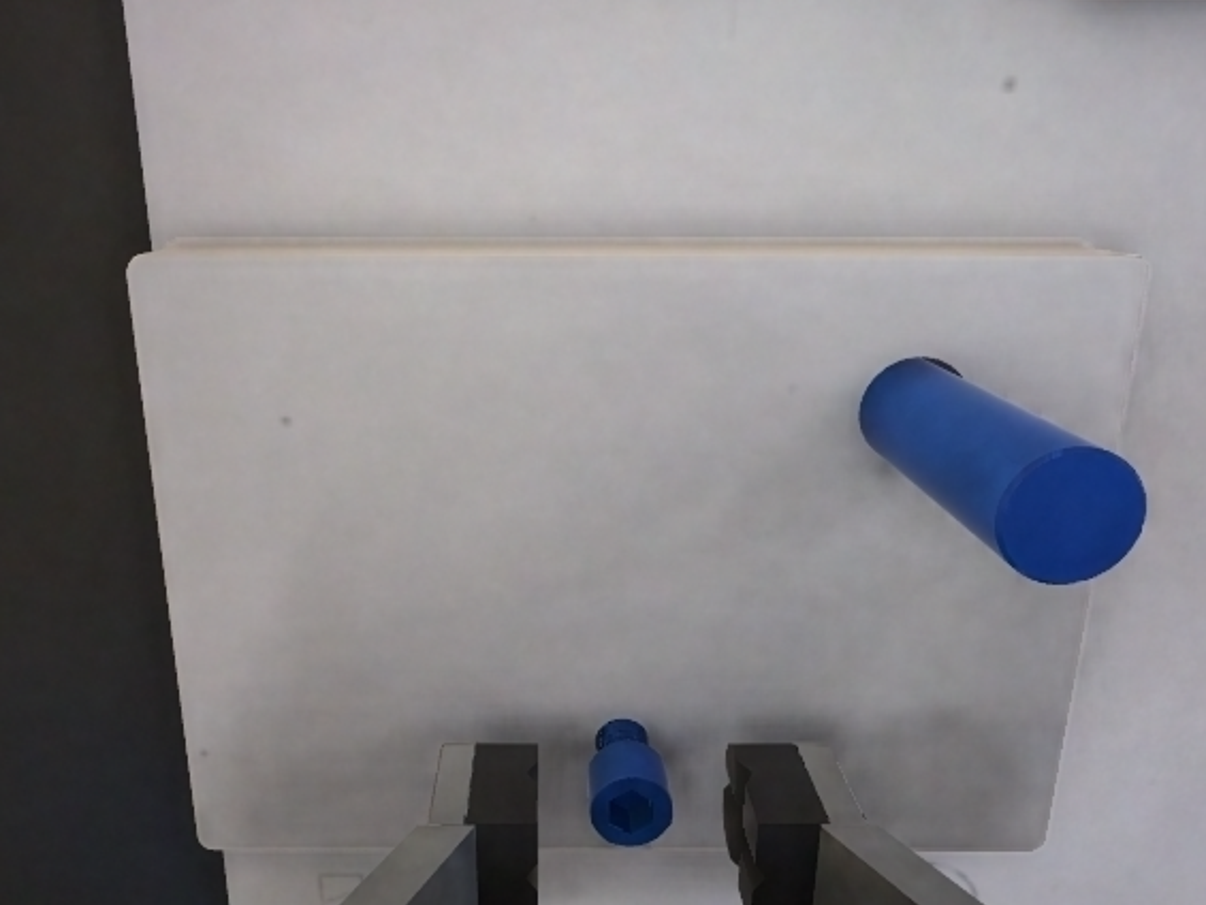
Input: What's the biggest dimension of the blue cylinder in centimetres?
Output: 3.9
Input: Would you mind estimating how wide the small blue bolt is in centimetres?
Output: 1.2
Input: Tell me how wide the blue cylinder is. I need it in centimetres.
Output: 1.6
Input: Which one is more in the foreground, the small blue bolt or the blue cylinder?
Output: blue cylinder
